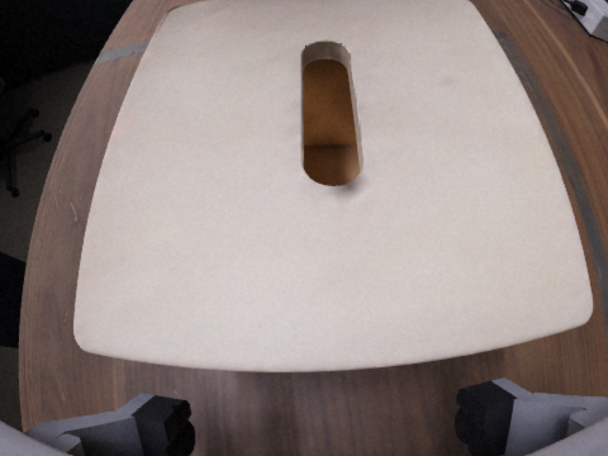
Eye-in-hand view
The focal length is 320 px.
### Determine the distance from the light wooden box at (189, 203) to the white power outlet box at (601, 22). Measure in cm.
54.8 centimeters.

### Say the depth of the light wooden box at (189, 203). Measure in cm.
8.1 centimeters.

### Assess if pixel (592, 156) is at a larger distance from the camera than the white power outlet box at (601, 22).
No.

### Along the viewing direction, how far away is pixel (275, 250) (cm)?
7.5 centimeters.

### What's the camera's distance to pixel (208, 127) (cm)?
8.9 centimeters.

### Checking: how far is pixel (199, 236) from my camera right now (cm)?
7.8 centimeters.

